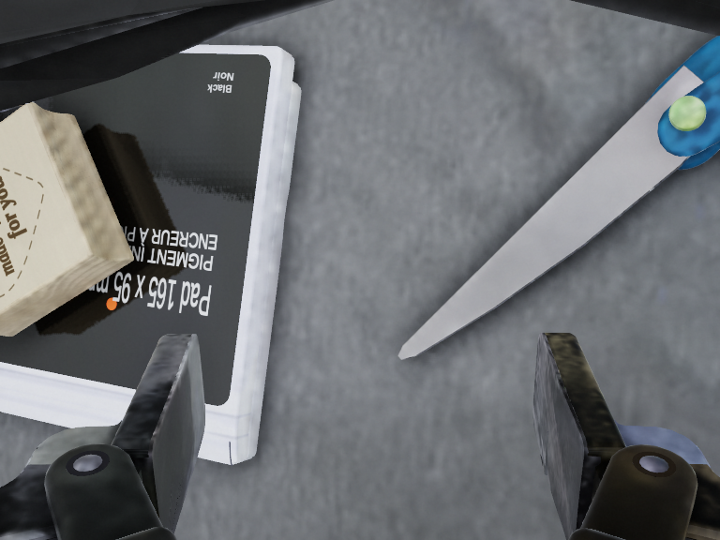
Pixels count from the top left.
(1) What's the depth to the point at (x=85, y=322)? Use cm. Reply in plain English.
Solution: From where the picture was taken, the point at (x=85, y=322) is about 25.7 cm away.
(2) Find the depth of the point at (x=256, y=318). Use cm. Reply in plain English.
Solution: Along the camera's viewing axis, the point at (x=256, y=318) is 24.1 cm out.
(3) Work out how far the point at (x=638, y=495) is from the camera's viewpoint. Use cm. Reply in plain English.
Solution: Along the camera's viewing axis, the point at (x=638, y=495) is 11.1 cm out.
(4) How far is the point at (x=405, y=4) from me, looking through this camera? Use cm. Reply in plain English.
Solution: Measured from the camera, the point at (x=405, y=4) is 24.4 cm away.
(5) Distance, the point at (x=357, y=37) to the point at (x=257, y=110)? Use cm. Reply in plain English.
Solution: The estimated distance from the point at (x=257, y=110) to the point at (x=357, y=37) is 3.7 cm.
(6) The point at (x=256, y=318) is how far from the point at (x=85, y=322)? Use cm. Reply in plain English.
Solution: The straight-line distance between the point at (x=85, y=322) and the point at (x=256, y=318) is 5.6 cm.
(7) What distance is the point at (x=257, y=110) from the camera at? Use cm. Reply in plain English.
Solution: The point at (x=257, y=110) lies at roughly 23.9 cm from the camera.
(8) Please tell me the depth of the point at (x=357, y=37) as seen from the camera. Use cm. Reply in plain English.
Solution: The camera sees the point at (x=357, y=37) at a depth of 24.7 cm.
